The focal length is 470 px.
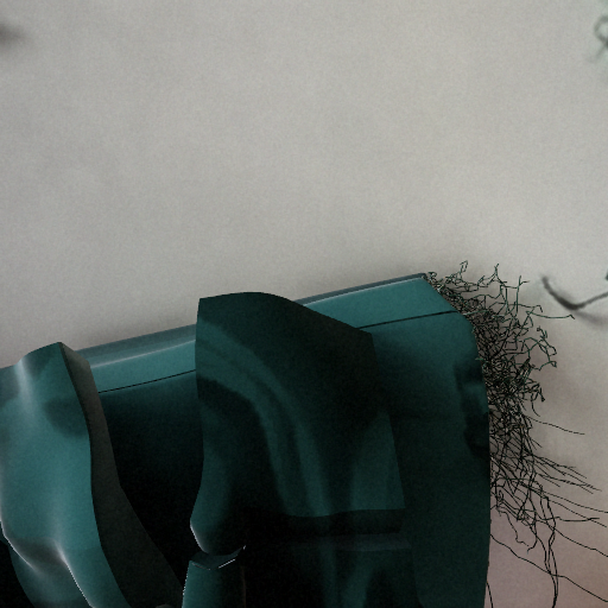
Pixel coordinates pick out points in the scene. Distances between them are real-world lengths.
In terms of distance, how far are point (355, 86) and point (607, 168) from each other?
74 millimetres

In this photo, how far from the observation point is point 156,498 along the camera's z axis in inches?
4.11

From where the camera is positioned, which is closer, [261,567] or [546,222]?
[261,567]

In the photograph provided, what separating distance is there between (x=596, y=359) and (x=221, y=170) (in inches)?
5.16

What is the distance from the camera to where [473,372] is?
0.322 feet

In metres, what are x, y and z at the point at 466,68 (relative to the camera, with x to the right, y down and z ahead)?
(0.042, -0.061, 0.121)

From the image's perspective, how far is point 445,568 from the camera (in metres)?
0.11

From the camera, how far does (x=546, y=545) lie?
17.7cm

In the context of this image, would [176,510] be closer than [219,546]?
No

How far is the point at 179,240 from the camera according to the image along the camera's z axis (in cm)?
13.7

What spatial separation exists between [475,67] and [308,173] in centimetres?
5.1

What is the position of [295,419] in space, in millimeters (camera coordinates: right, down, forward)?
(-1, 18, 72)

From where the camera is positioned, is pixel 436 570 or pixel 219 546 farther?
pixel 436 570

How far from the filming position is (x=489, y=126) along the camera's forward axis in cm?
12.6

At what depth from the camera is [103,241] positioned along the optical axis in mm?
137

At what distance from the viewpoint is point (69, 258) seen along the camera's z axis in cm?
13.9

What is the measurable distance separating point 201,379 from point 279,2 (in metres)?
0.10
